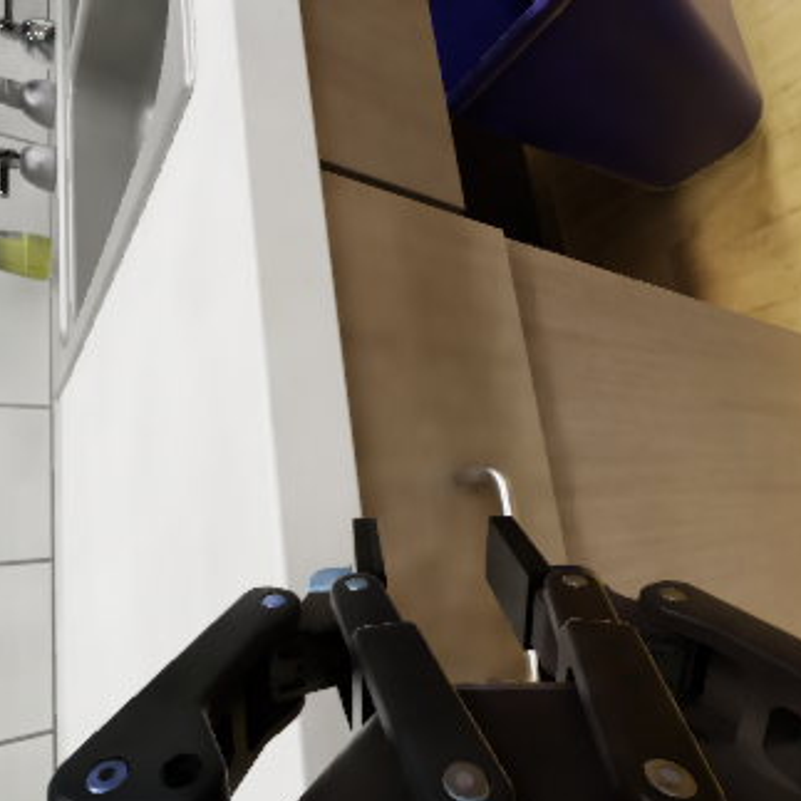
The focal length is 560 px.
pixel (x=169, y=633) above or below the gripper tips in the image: below
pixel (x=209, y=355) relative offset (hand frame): left 8.8 centimeters, up 4.5 centimeters, forward 10.8 centimeters
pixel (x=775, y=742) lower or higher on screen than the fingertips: lower
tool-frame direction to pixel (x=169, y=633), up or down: down
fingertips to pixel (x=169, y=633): 19.4 centimeters
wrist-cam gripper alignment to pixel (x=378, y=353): left 0.8 centimeters, up 4.4 centimeters
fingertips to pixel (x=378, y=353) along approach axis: 12.9 centimeters
